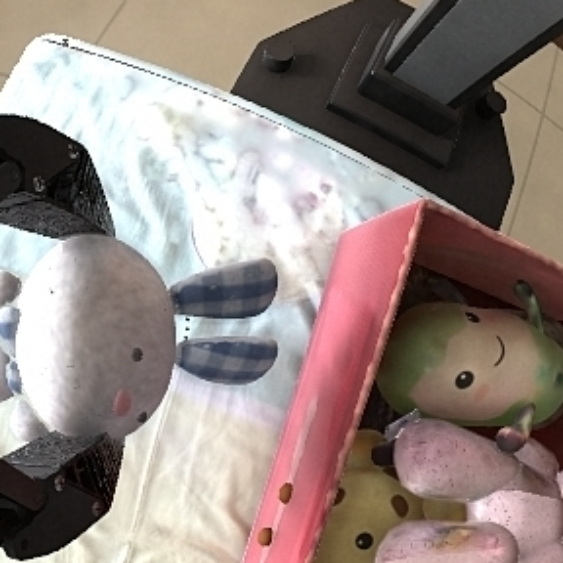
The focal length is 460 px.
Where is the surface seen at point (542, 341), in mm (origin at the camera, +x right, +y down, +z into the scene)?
(149, 29, 235)

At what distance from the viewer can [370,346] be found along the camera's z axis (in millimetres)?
194

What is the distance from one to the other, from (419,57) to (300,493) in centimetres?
66.0

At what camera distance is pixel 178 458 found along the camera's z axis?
0.295m

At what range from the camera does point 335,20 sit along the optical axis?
83.3cm

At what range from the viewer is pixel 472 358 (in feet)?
0.700

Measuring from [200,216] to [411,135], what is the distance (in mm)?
623

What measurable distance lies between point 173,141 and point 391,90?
55.8cm

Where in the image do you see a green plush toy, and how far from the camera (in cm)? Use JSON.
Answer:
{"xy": [454, 354], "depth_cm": 21.5}

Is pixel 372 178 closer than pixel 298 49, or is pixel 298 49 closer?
pixel 372 178

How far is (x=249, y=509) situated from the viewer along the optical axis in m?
0.300

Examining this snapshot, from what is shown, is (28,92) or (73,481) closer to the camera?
(73,481)

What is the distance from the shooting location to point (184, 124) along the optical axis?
308 mm

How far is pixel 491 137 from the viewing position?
0.872 m

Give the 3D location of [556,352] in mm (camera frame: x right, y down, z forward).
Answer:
(162, 37, 238)

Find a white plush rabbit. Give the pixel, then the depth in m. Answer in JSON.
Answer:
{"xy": [61, 370], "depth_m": 0.134}

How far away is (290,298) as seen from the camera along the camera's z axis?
12.33 inches

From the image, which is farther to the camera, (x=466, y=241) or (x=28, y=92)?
(x=28, y=92)

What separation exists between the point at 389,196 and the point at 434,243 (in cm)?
8.9
